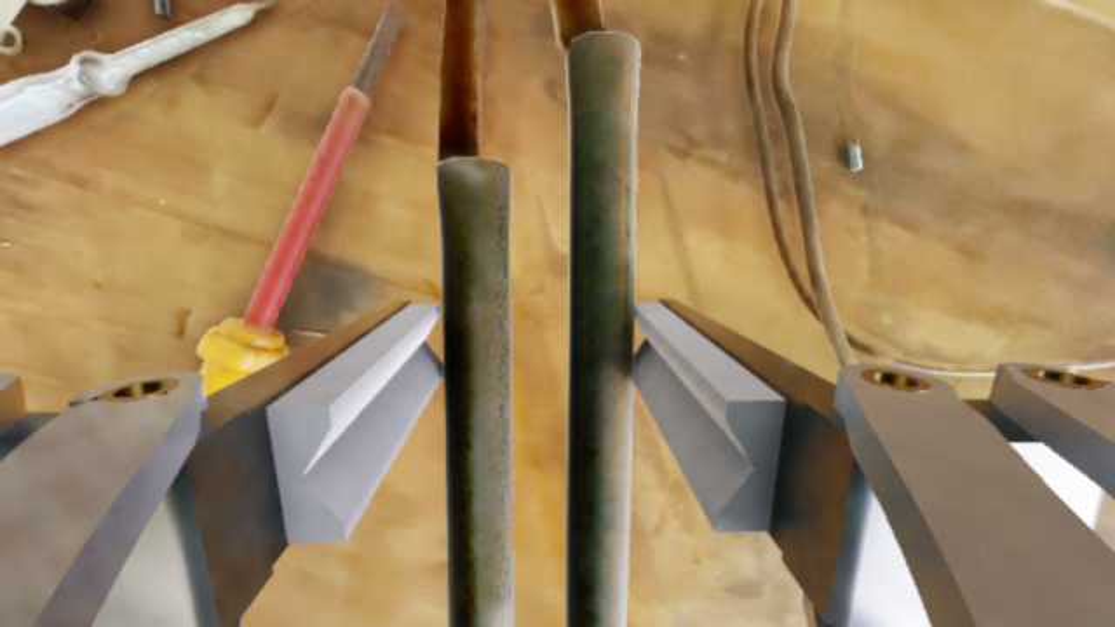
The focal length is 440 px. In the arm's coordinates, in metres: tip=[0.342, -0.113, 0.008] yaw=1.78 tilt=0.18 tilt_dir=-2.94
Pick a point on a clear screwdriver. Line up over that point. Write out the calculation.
Clear screwdriver: pixel (74, 82)
Spot straight below the gripper: (537, 322)
Error right in the picture ≈ -0.150 m
Error up in the picture ≈ 0.080 m
Picture right, in the arm's axes = (cos(yaw), sin(yaw)) = (cos(1.78), sin(1.78)) = (-0.208, 0.978)
Picture up, in the arm's axes = (-sin(yaw), cos(yaw)) = (-0.978, -0.208)
Move = error right × picture right + error up × picture up = -0.150 × (-0.208, 0.978) + 0.080 × (-0.978, -0.208) = (-0.047, -0.163) m
New position = tip + move = (0.342, -0.113) + (-0.047, -0.163) = (0.295, -0.276) m
Length of the move = √((-0.047)² + (-0.163)²) = 0.170 m
Lined up to begin with (within 0.02 m)? 0.170 ≥ 0.02, so no
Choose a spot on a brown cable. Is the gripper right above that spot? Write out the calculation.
Brown cable: pixel (807, 211)
Spot straight below the gripper: (537, 322)
Error right in the picture ≈ 0.077 m
Error up in the picture ≈ 0.034 m
Picture right, in the arm's axes = (cos(yaw), sin(yaw)) = (cos(1.78), sin(1.78)) = (-0.208, 0.978)
Picture up, in the arm's axes = (-sin(yaw), cos(yaw)) = (-0.978, -0.208)
Move = error right × picture right + error up × picture up = 0.077 × (-0.208, 0.978) + 0.034 × (-0.978, -0.208) = (-0.049, 0.068) m
New position = tip + move = (0.342, -0.113) + (-0.049, 0.068) = (0.293, -0.045) m
Length of the move = √((-0.049)² + 0.068²) = 0.084 m
Lined up (within 0.02 m)? 0.084 ≥ 0.02, so no
